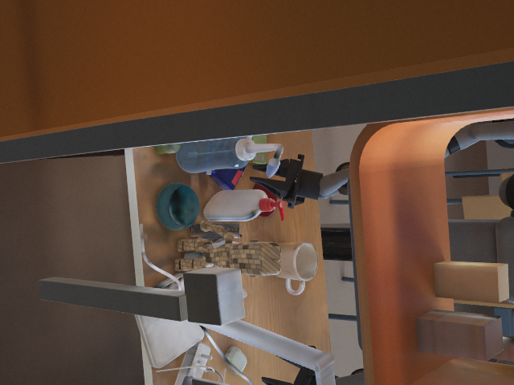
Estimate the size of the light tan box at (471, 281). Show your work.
Physical size ≈ 10.7 cm
Edges: (434, 280), (508, 283)
Size in pixels = √((508 − 434)² + (283 − 280)²) = 74 px
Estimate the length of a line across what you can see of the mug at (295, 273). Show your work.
Physical size ≈ 12.3 cm
Edges: (293, 294), (300, 242)
Size in pixels = √((300 − 293)² + (294 − 242)²) = 52 px
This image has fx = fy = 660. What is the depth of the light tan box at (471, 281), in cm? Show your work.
Depth = focal length × physical size ÷ size in pixels = 660 × 10.7 ÷ 74 = 95.4 cm
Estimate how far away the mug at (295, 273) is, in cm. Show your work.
Depth = focal length × physical size ÷ size in pixels = 660 × 12.3 ÷ 52 = 156.1 cm
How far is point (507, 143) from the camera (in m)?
1.321
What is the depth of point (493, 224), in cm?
155.6
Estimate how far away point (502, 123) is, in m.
1.291
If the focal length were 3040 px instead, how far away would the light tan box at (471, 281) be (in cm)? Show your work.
Depth = focal length × physical size ÷ size in pixels = 3040 × 10.7 ÷ 74 = 439.6 cm
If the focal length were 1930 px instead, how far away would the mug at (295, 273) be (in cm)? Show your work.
Depth = focal length × physical size ÷ size in pixels = 1930 × 12.3 ÷ 52 = 456.5 cm
